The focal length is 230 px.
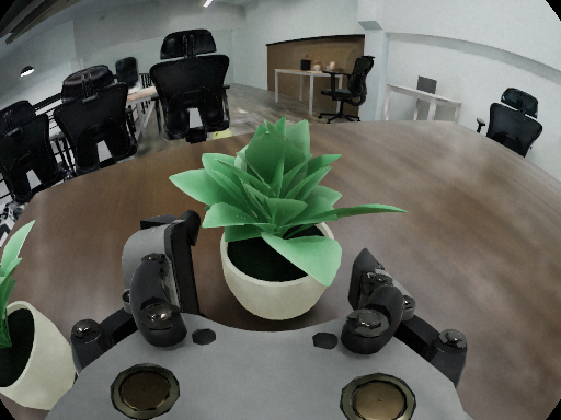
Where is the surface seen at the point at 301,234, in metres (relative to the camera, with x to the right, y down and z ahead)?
(0.012, 0.014, 0.129)

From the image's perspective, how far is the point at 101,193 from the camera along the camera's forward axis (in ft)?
0.797

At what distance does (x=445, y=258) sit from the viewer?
0.157 m

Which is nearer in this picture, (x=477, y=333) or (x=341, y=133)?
(x=477, y=333)

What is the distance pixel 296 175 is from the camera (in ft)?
0.309

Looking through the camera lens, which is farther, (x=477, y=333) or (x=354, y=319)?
(x=477, y=333)

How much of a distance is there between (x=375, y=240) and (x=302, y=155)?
0.124 meters

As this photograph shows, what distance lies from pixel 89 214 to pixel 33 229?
105 mm

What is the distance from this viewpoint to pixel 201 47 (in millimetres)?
1134

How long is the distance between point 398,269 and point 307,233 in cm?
8.1

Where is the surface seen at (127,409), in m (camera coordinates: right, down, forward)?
(-0.024, 0.031, 0.021)

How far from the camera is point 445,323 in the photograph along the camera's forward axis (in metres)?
0.112

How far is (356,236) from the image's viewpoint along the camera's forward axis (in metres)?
0.183

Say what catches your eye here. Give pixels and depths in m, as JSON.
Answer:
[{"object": "chair", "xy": [189, 106], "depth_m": 1.314}, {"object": "green plant", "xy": [263, 276], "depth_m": 0.106}]

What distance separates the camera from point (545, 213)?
0.669ft

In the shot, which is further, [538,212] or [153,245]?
[538,212]

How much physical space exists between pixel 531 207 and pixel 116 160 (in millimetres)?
1962

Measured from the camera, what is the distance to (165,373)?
1.23 inches
